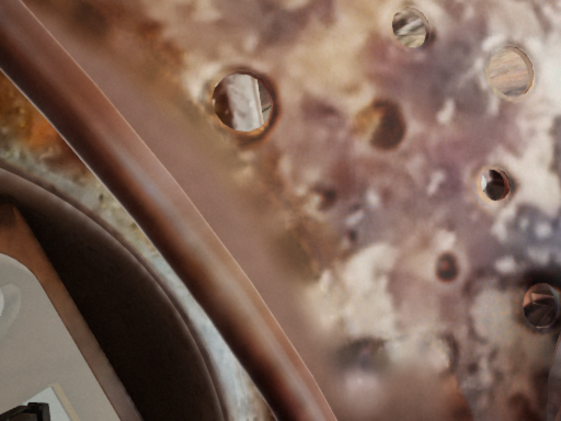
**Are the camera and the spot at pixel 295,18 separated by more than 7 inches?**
no

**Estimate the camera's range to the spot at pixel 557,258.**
4.4 inches

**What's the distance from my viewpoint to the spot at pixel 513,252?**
4.3 inches

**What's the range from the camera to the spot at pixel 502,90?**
39.1 inches

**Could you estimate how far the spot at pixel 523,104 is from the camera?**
4.5 inches

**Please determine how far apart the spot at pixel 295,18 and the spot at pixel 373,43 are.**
0.7 inches

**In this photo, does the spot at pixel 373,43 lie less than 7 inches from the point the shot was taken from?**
yes

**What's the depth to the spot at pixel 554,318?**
4.4 inches

